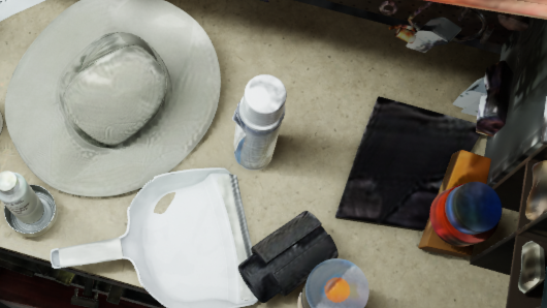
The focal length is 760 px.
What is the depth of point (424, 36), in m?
1.292
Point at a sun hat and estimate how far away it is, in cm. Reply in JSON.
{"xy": [130, 123], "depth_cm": 129.3}
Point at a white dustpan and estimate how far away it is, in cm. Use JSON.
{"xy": [201, 209], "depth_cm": 133.3}
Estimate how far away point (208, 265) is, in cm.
129.9
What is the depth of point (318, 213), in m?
1.338
